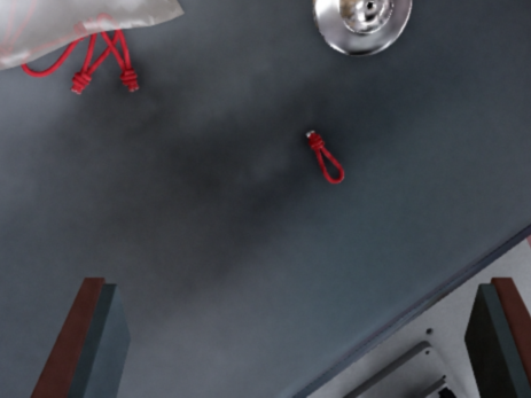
### Relative to the hand, does the spot at pixel column 194, row 21 fall on the left or right? Use a full sentence.
Aligning the TCP with the spot at pixel column 194, row 21 requires a shift to the left.

### how far away is the spot at pixel column 306, row 344 from the camera in this shot
Use a full sentence.
The camera is separated from the spot at pixel column 306, row 344 by 0.39 m.

### How much left-right adjustment before the fingers are lined up with the spot at pixel column 306, row 344? Use a full sentence.
Lining my fingers up with the spot at pixel column 306, row 344 takes a sideways move of 0.01 m to the right.

